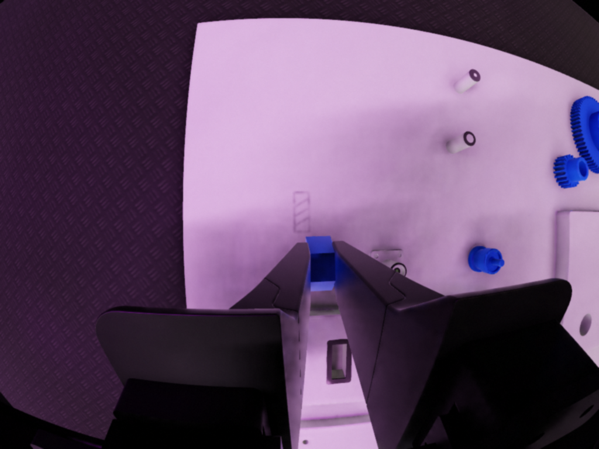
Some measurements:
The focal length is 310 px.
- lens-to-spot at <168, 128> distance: 150mm
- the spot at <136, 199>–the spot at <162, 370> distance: 132mm
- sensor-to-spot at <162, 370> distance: 40mm
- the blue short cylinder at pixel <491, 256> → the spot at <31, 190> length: 277mm
